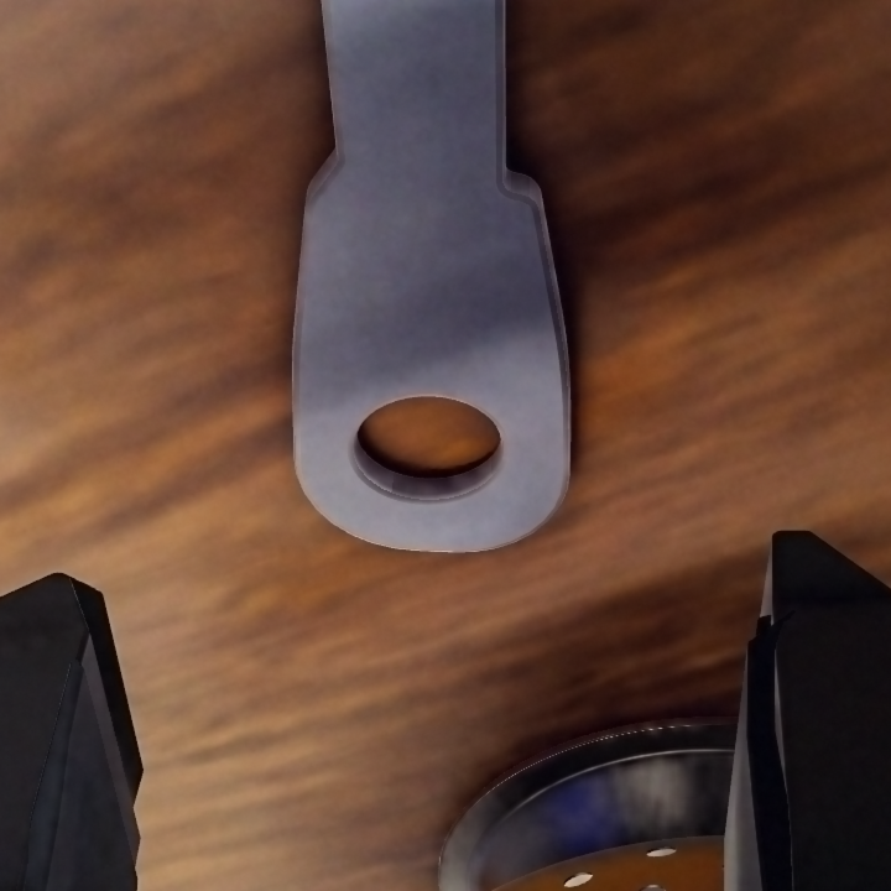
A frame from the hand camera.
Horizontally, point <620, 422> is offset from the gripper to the right.
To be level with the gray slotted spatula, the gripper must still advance 3 centimetres.
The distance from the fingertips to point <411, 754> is 7 centimetres.
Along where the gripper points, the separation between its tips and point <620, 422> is 4 centimetres.
